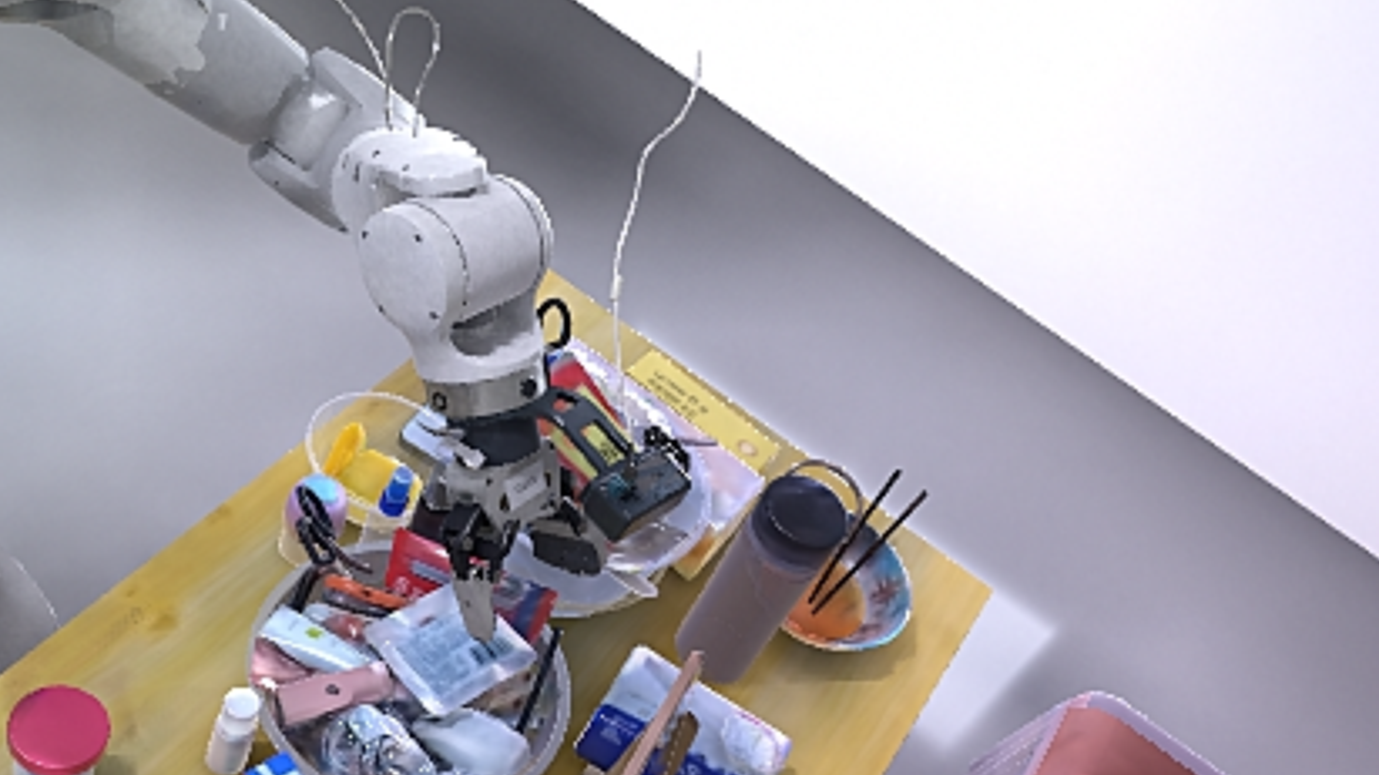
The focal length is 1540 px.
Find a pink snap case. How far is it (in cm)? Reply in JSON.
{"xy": [320, 689], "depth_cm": 113.1}
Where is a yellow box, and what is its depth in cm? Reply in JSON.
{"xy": [655, 374], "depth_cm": 150.0}
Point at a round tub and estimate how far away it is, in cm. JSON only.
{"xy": [555, 722], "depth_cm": 123.1}
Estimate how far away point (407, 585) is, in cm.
125.1
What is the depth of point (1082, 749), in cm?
184.1
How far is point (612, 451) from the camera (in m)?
1.27
